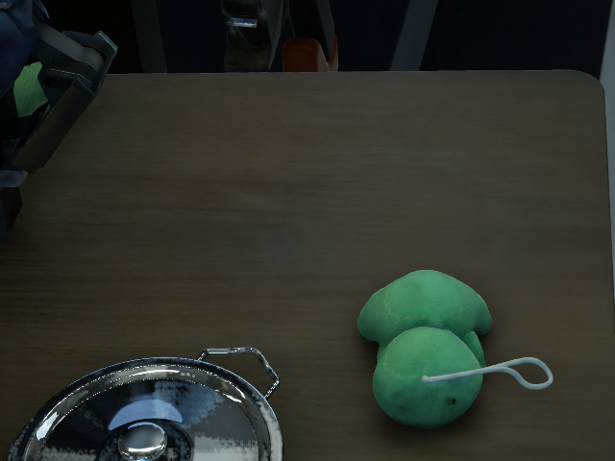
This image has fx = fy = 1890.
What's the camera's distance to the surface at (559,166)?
82.9 cm
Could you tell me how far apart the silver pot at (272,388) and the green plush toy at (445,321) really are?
7.2 cm
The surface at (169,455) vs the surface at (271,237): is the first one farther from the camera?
no
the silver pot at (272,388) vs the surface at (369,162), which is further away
the surface at (369,162)
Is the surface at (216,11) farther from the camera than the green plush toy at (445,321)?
yes
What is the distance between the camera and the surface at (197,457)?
67.5 cm
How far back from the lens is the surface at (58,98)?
74.2 cm
